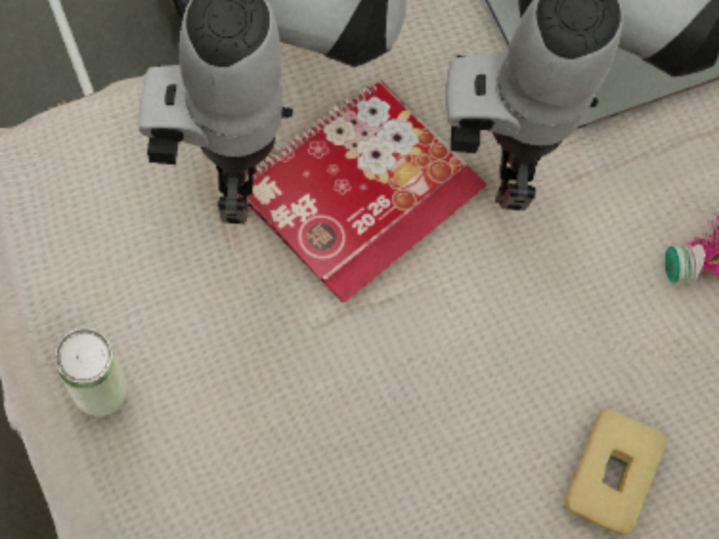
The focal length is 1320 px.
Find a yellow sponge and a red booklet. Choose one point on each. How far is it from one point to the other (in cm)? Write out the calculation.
Yellow sponge: at (639, 459), depth ≈ 130.7 cm
Red booklet: at (394, 159), depth ≈ 143.8 cm
Gap across the image ≈ 38.0 cm
Depth gap = 143.8 - 130.7 = 13.1 cm
Distance = sqrt(gap across the image^2 + depth gap^2) = sqrt(38.0^2 + 13.1^2) = 40.2 cm
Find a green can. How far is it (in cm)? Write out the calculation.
Pixel: (85, 366)
Edges: (65, 385), (117, 359)
Size in the image = sqrt((117 - 65)^2 + (385 - 359)^2) = 58 px
Actual size ≈ 5.3 cm
Distance from the camera = focal length * actual size / size in the image = 1320 * 5.3 / 58 = 120.6 cm
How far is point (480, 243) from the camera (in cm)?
142.1
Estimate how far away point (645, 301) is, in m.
1.401
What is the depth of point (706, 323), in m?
1.392
